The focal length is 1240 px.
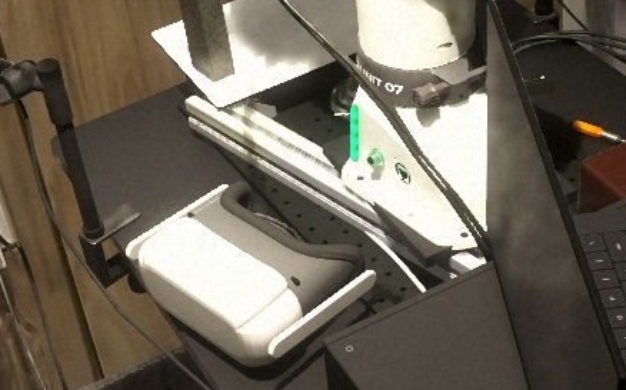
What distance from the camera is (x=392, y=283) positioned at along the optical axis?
121.2 cm

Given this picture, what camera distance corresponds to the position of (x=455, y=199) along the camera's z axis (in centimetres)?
101.6

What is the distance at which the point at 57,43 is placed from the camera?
5.671ft

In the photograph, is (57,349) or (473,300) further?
(57,349)

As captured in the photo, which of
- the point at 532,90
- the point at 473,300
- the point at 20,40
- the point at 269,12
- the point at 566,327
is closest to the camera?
the point at 566,327

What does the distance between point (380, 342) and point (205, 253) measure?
0.736 feet

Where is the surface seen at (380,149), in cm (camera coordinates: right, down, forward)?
(6.6, -4.5, 121.7)

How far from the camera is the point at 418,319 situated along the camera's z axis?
1.010 metres

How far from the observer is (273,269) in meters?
1.134

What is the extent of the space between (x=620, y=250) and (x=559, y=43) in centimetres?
52.9

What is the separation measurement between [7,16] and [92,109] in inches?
8.28

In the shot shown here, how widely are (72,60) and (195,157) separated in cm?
43.4

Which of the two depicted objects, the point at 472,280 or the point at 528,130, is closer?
the point at 528,130

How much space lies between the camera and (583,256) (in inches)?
28.09

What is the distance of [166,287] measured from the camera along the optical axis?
46.01 inches

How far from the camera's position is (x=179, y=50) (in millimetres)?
1474

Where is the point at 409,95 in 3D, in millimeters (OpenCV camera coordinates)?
(90, -93, 1163)
